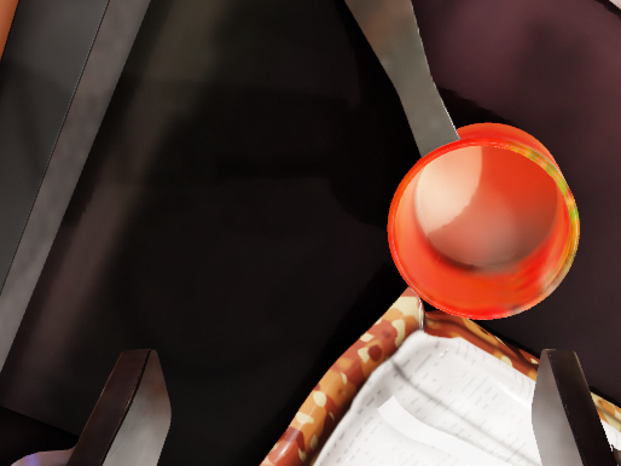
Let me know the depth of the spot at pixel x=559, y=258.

0.202 m

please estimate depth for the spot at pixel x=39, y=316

0.295 m

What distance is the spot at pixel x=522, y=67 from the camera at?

0.223 m

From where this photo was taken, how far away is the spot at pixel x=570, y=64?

0.221 m

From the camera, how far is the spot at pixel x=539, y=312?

0.270 m

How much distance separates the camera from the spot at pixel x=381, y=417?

0.267 m

